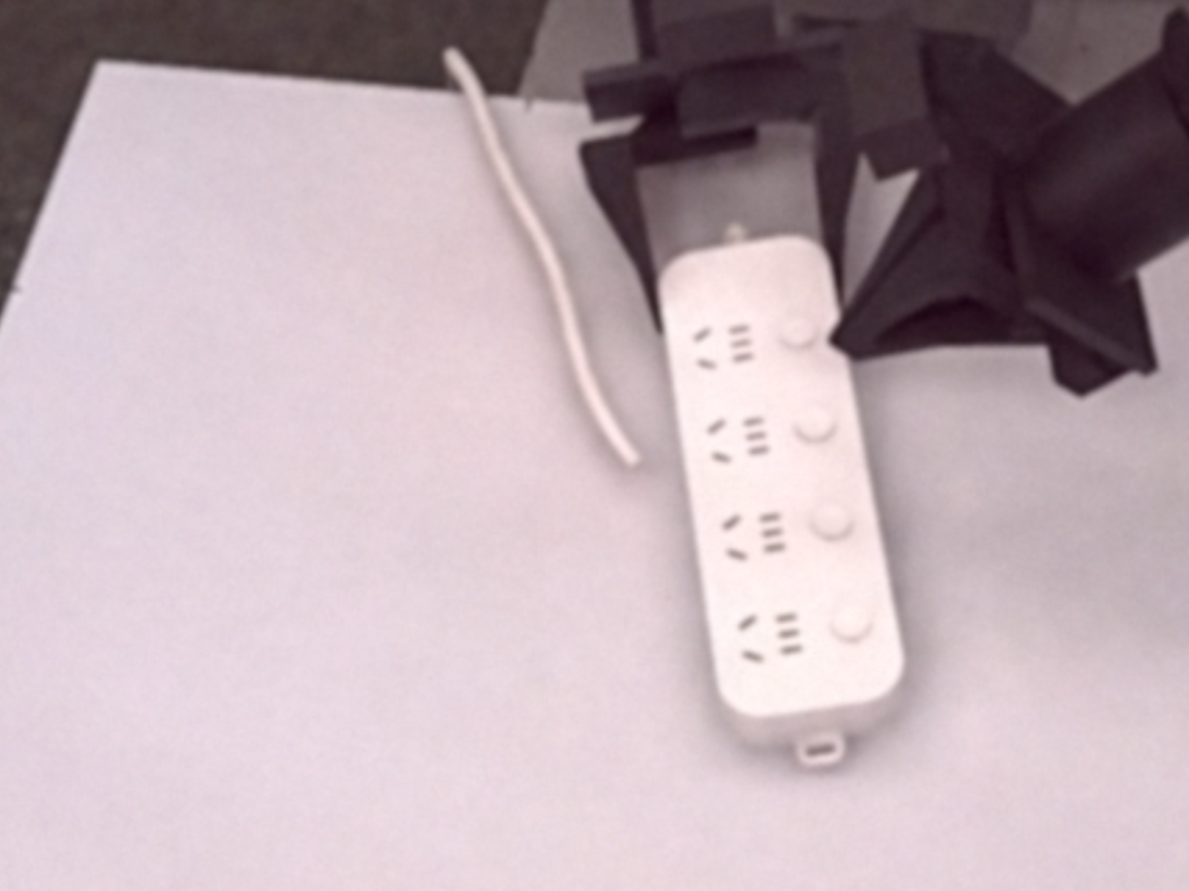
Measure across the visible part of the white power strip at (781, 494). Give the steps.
Physical size ~ 6.7 cm
Edge pixels: (690, 508), (868, 481)
Apparent size = sqrt((868 - 690)**2 + (508 - 481)**2) = 180 px
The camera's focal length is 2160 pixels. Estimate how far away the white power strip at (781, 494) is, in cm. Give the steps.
Depth = focal length * physical size / apparent size = 2160 * 6.7 / 180 = 80.4 cm
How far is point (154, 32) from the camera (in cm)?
185.1
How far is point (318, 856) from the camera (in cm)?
81.9
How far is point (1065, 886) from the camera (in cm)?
76.4
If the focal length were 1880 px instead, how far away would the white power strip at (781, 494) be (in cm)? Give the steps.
Depth = focal length * physical size / apparent size = 1880 * 6.7 / 180 = 70.0 cm
